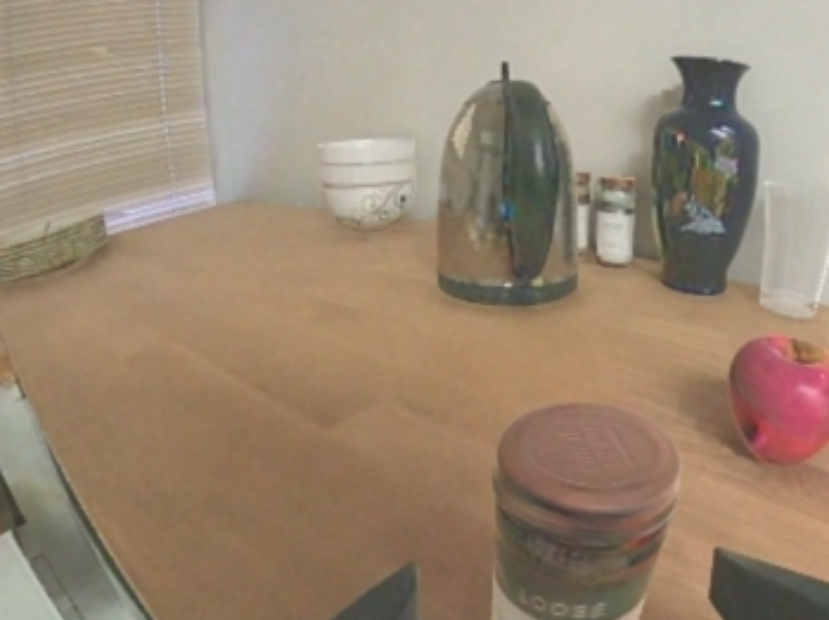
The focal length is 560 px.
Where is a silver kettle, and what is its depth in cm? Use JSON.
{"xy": [519, 164], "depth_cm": 42.0}
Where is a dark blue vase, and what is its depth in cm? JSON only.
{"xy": [692, 164], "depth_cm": 49.1}
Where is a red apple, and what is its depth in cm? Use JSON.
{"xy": [794, 389], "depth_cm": 25.8}
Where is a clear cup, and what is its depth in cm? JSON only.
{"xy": [794, 221], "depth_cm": 46.4}
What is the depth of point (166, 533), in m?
0.26
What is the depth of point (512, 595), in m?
0.14
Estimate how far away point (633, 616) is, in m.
0.15
